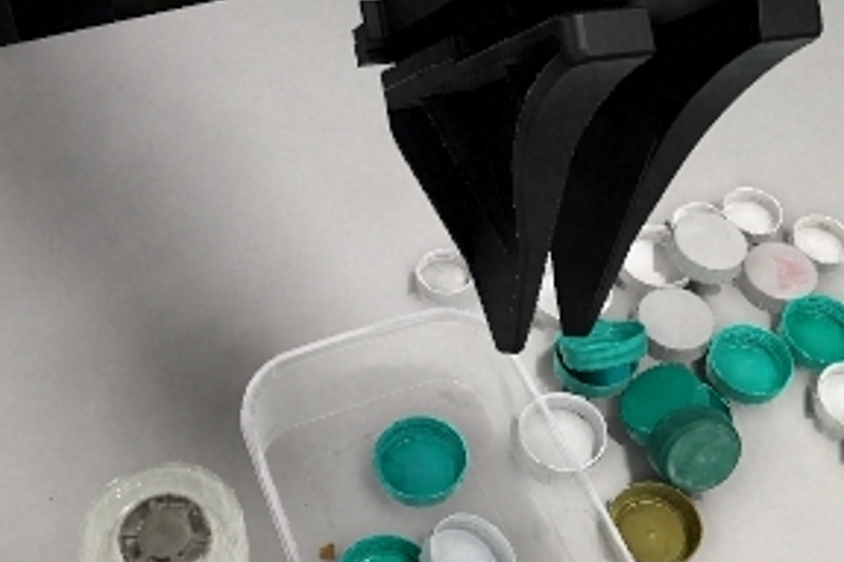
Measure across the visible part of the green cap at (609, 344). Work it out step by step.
Actual size ≈ 3.8 cm
Edges: (563, 352), (646, 338)
Apparent size = √((646 − 563)² + (352 − 338)²) = 84 px
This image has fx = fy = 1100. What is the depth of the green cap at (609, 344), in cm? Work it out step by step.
Distance = focal length × actual size ÷ apparent size = 1100 × 3.8 ÷ 84 = 49.8 cm
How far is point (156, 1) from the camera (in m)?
1.072
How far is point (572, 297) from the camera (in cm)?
32.7
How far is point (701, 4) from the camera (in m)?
0.253
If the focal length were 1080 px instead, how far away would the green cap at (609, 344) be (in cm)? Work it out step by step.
Distance = focal length × actual size ÷ apparent size = 1080 × 3.8 ÷ 84 = 48.9 cm
